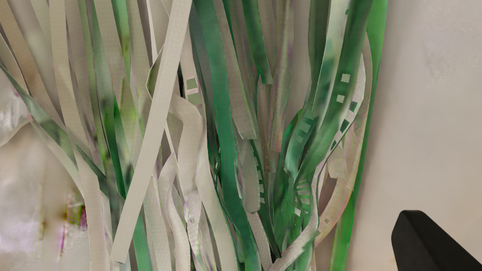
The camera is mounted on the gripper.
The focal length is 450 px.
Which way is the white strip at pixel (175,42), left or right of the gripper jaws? Left.
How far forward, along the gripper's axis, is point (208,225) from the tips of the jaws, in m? Roughly 0.117 metres.
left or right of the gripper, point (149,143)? Left.
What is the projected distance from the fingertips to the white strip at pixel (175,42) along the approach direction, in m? Roughly 0.131 metres.
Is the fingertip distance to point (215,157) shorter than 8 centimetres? No.
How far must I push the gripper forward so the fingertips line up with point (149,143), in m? Roughly 0.110 metres.
